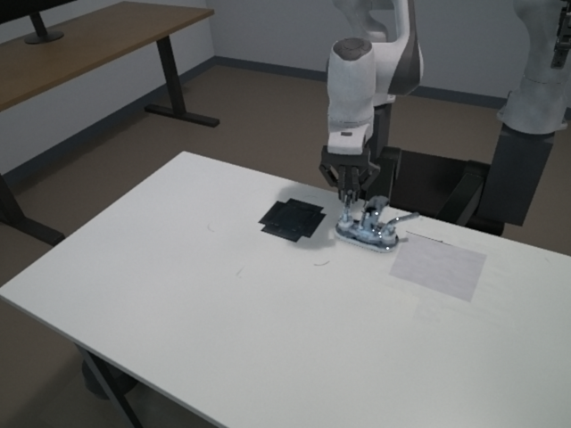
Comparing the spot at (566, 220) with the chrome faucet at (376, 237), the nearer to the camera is the chrome faucet at (376, 237).
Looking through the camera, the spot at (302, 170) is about two hundred forty-eight centimetres away.
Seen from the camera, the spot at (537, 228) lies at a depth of one hundred ninety-nine centimetres.
